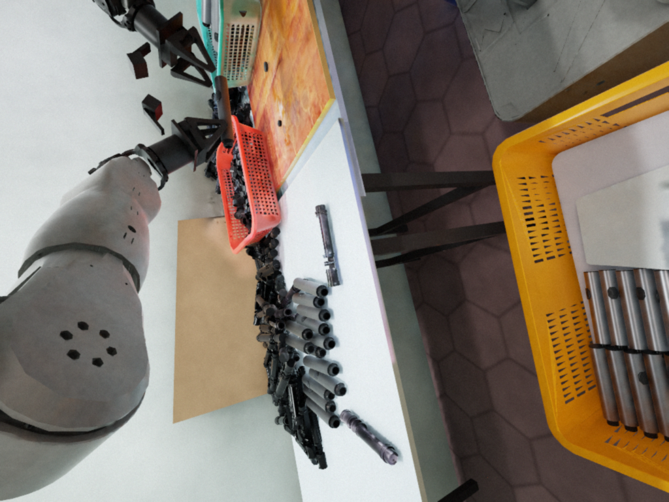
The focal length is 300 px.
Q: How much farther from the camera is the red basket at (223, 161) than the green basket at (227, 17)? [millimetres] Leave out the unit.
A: 286
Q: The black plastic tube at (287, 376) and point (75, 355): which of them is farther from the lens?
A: black plastic tube at (287, 376)
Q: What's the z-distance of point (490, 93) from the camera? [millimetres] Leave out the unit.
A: 697
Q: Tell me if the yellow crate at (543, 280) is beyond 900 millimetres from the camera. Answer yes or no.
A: no
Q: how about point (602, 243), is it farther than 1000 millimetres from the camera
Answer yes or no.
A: no
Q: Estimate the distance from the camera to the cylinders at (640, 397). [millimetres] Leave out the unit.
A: 530
